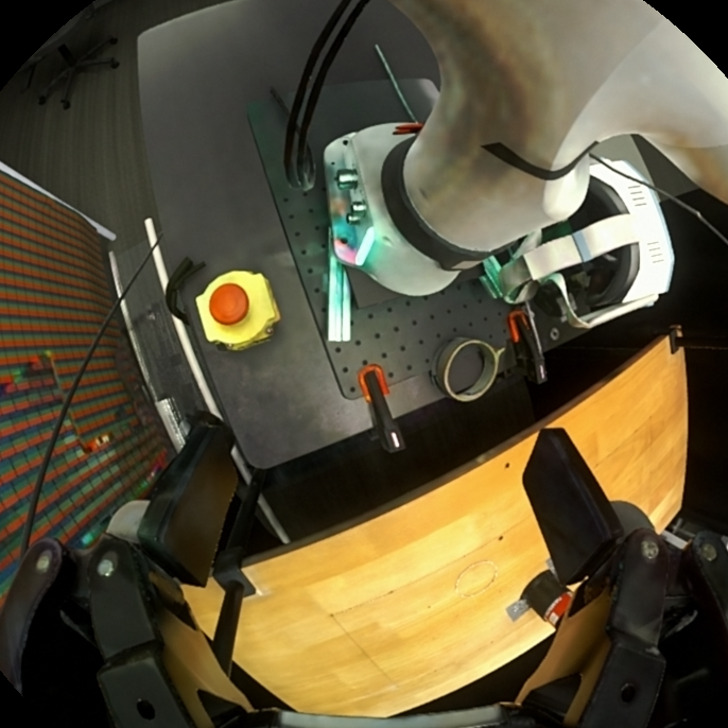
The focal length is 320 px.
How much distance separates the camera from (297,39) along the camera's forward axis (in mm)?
356

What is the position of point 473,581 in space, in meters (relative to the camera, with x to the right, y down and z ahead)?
(0.185, 0.364, 0.436)

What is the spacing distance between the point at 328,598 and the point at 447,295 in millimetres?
466

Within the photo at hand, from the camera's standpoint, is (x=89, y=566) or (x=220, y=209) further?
(x=220, y=209)

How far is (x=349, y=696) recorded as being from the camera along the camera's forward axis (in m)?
0.409

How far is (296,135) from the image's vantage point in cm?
35.9

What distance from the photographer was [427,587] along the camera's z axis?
1.378 feet

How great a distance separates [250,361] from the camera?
0.376 m

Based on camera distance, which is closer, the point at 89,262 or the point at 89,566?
the point at 89,566

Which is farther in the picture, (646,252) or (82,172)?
(82,172)

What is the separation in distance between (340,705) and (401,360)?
0.731 m

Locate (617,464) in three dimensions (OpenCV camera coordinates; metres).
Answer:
(0.513, 0.196, 0.491)

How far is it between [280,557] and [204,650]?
403 mm

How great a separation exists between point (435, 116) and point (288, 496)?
1328 millimetres

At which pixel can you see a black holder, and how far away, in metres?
(549, 590), 0.427 metres

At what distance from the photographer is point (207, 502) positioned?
0.067 m

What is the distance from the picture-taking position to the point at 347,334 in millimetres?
359

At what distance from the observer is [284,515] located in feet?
4.023
